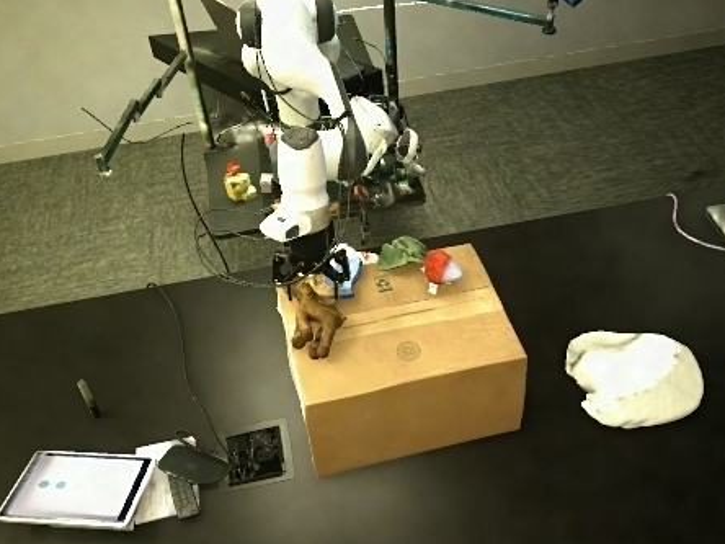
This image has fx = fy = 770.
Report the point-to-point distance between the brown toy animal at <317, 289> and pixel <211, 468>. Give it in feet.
1.5 ft.
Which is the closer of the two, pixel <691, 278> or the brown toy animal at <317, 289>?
The brown toy animal at <317, 289>.
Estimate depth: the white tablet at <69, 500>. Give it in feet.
5.2 ft.
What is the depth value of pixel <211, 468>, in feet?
5.6 ft.
